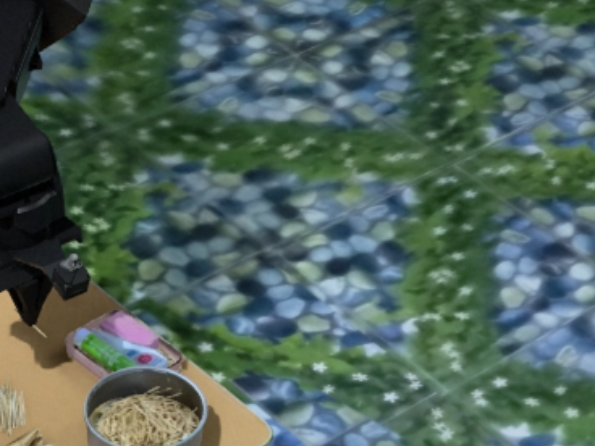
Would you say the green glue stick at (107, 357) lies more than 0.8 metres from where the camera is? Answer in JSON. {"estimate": true}
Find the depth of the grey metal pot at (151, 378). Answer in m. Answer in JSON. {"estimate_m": 1.91}
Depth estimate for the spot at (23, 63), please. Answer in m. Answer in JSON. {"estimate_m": 1.83}
